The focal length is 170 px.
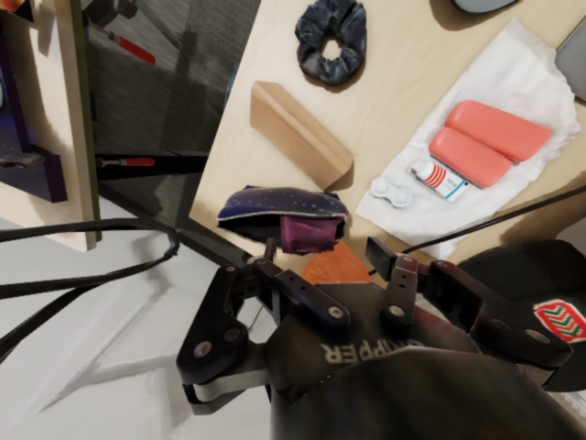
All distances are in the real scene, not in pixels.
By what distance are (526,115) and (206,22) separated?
4.347 ft

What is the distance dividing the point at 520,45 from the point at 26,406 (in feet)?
4.327

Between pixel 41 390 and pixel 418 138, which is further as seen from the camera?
pixel 41 390

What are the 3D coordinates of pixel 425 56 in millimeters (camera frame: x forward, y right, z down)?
(223, 173, -214)

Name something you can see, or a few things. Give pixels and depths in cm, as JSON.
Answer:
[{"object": "brown elongated block", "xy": [307, 140], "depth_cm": 22.3}, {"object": "small toothpaste", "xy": [448, 190], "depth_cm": 25.9}, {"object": "red case", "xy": [521, 145], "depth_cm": 21.7}, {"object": "dark scrunchie", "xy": [354, 42], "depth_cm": 21.3}, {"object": "navy pouch", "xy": [245, 207], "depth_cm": 21.0}]

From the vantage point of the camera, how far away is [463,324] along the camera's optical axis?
91 mm

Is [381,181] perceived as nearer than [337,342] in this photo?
No

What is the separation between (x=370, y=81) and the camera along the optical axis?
0.790 feet

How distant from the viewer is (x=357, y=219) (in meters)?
0.308

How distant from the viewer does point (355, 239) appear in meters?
0.321

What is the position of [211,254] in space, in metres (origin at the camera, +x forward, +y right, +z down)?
(1.301, -0.625, 0.262)

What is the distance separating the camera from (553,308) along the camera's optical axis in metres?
0.236

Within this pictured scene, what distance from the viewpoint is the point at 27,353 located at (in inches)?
22.40

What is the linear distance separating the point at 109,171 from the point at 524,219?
89.2 centimetres

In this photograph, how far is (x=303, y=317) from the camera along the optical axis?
0.075 meters

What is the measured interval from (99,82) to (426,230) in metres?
1.860

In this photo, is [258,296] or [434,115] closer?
[258,296]

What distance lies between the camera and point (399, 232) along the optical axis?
299mm
